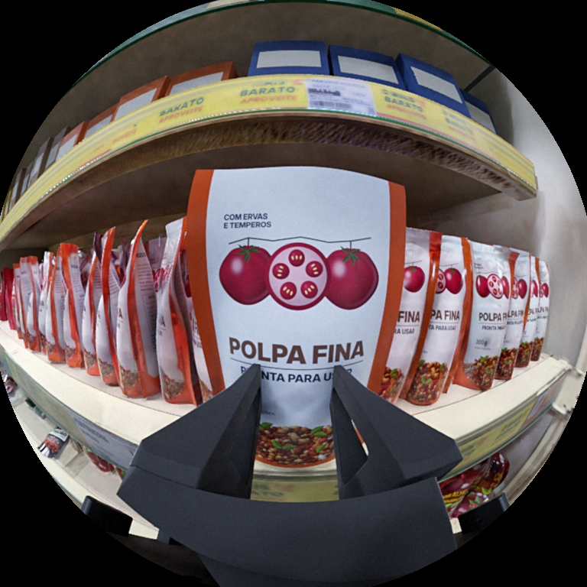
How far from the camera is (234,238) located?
0.09 metres

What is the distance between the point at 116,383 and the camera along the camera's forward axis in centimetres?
16.7

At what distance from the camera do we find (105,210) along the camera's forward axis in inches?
18.62

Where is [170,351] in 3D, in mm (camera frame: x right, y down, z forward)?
(-106, 51, 155)

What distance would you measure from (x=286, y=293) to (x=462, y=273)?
19.6 cm

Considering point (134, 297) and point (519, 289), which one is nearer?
point (134, 297)

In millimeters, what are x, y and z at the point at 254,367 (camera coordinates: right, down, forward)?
(-18, 34, 90)

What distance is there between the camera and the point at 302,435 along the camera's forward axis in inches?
3.82

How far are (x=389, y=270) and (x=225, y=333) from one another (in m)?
0.09

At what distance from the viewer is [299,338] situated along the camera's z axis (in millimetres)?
92

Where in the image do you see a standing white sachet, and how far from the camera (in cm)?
(488, 277), 16.9 cm

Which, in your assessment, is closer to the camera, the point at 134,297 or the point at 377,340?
the point at 377,340

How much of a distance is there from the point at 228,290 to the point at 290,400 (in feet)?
0.20

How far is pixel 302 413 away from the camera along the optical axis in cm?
9.5

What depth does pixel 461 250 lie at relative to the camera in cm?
17.5

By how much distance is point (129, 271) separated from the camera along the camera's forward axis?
0.458ft

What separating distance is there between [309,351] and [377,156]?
0.38 metres

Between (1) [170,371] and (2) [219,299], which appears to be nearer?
(2) [219,299]
